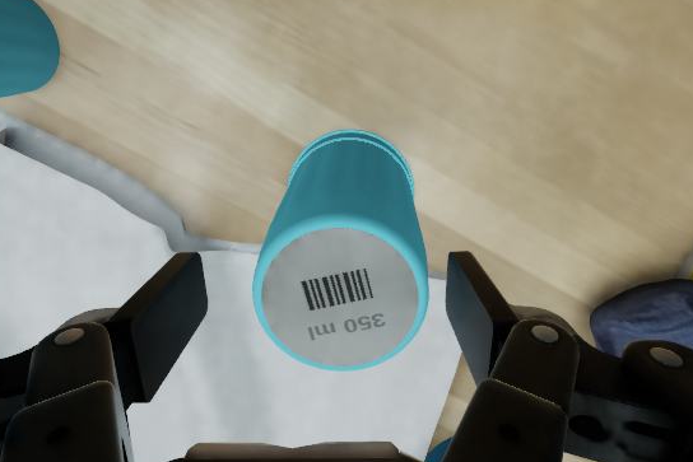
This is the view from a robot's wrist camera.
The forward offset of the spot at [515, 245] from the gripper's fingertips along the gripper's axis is 3.8 in.
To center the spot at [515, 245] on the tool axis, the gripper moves 4.3 in to the right and 1.4 in down.
